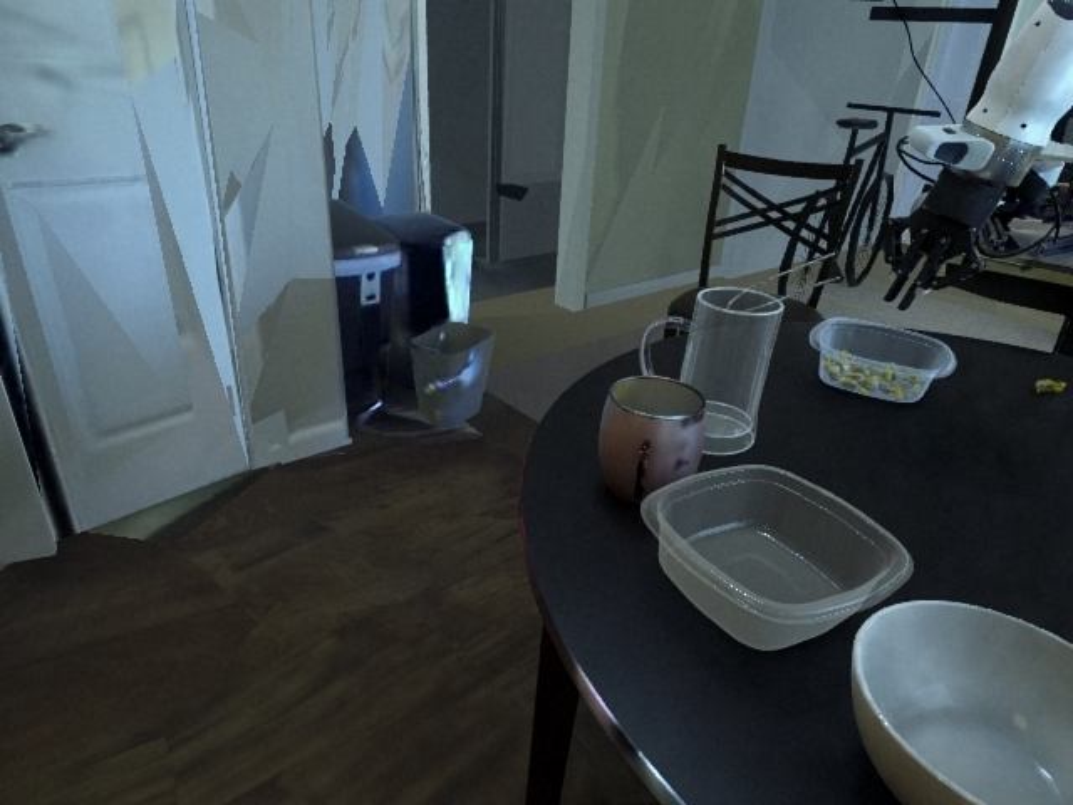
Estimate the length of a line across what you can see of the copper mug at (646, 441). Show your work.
Actual size ≈ 9.3 cm
Opposite edges: (598, 441), (703, 441)
Apparent size = 703 - 598 = 105 px
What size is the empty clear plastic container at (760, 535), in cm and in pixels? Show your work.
Actual size ≈ 16.8 cm
Opposite edges: (682, 479), (849, 616)
Apparent size = √((849 - 682)² + (616 - 479)²) = 216 px
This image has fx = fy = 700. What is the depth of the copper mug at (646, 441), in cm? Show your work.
Depth = focal length · actual size / apparent size = 700 · 9.3 / 105 = 62.0 cm
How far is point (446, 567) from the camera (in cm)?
168.1
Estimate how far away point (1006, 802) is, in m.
0.40
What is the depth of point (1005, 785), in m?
0.41
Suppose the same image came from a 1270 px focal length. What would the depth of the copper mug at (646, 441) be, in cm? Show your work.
Depth = focal length · actual size / apparent size = 1270 · 9.3 / 105 = 112.5 cm
